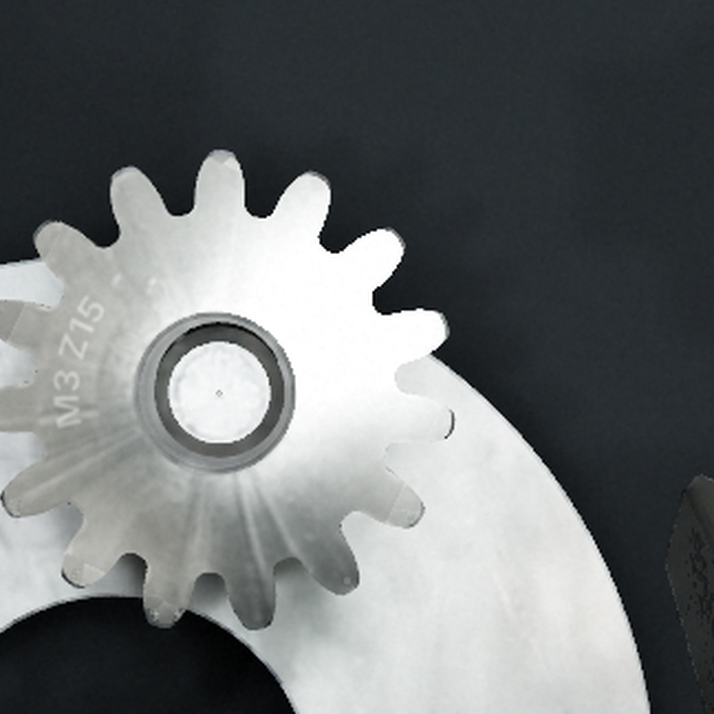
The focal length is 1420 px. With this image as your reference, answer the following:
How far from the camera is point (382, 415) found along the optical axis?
14.9 cm

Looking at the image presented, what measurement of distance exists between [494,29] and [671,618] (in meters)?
0.081

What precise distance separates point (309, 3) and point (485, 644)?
8.6 cm

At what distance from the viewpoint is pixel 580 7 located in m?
0.189

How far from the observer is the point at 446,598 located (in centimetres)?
18.0

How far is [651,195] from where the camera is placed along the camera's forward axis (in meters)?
0.190

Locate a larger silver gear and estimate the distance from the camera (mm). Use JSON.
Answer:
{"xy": [280, 501], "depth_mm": 148}

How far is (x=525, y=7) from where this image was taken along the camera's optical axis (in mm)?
188

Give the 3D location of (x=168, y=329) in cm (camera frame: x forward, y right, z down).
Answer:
(14.8, -2.0, -0.3)

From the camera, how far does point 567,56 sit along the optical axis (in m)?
0.189

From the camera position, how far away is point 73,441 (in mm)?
146

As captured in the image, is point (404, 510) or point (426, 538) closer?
point (404, 510)

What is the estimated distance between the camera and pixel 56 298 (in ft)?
0.576

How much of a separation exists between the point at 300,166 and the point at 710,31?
0.056m

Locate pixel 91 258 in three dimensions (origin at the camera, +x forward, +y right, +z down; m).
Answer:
(0.146, -0.028, -0.010)

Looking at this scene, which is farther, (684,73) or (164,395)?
(684,73)
